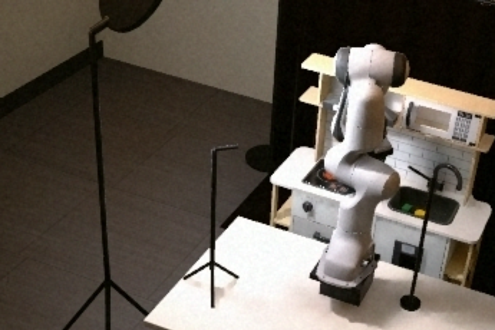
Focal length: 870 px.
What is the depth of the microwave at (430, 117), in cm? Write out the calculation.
True size ≈ 26.9 cm
Endpoints: (403, 110), (477, 130)
Size in pixels = √((477 - 403)² + (130 - 110)²) = 77 px
Distance from the camera = focal length × true size / size in pixels = 870 × 26.9 / 77 = 303.9 cm
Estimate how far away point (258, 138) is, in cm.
451.6
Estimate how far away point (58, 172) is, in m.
4.040
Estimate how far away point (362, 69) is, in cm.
246.2
